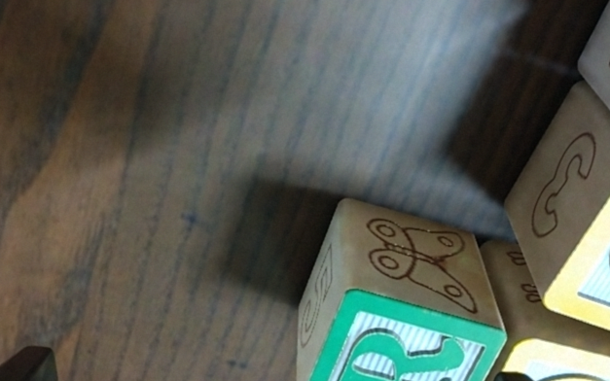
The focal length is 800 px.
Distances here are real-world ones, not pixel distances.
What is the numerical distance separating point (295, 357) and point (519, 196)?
0.061 m

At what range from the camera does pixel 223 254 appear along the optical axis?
165 millimetres

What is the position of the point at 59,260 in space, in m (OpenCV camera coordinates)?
(-0.052, 0.015, 0.167)

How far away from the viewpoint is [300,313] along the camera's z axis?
16.7 centimetres

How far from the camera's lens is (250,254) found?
16.5cm

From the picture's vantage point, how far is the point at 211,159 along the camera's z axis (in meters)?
0.155

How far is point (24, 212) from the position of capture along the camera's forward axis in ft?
0.529

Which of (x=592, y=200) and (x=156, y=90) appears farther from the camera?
(x=156, y=90)

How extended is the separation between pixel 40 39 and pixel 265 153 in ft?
0.156

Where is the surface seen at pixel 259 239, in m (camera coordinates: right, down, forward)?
(-0.009, 0.010, 0.164)

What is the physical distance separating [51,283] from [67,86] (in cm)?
4.7

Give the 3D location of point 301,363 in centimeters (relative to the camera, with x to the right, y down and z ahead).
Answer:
(-0.1, 3.2, 15.1)

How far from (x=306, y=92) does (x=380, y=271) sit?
35 mm

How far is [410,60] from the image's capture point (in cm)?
14.4

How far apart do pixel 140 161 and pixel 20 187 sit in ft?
0.086

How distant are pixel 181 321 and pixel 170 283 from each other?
10mm

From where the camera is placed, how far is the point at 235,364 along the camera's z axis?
0.180m

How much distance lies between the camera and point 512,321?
14.1cm

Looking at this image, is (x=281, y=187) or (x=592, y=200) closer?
(x=592, y=200)

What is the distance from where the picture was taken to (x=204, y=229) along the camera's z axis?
16.3cm

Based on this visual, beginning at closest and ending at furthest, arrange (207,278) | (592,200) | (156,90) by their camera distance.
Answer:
1. (592,200)
2. (156,90)
3. (207,278)

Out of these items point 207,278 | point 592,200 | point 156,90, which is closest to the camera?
point 592,200

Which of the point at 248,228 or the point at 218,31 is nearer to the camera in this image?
the point at 218,31
